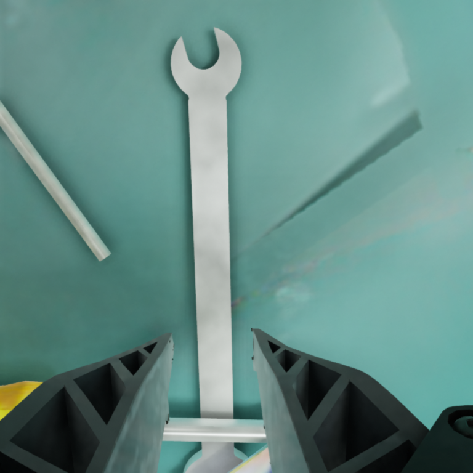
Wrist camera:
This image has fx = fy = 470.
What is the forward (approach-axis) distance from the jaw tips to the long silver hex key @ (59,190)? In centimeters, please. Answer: 1.3 cm
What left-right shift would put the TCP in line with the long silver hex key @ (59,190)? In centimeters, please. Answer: left: 3.9 cm
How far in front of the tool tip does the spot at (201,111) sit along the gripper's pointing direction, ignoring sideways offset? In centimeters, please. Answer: 1.2 cm
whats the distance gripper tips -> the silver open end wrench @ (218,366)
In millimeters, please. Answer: 14 mm
